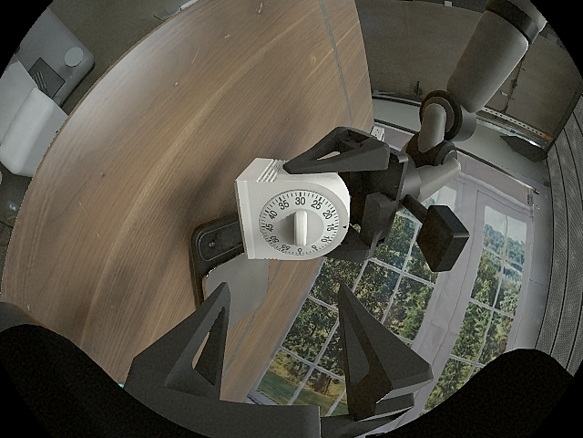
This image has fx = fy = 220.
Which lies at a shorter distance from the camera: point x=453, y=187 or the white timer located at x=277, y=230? white timer located at x=277, y=230
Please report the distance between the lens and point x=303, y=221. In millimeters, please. 159
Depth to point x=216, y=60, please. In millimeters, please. 204
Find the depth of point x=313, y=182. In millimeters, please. 154
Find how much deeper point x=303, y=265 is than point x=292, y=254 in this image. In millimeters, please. 440
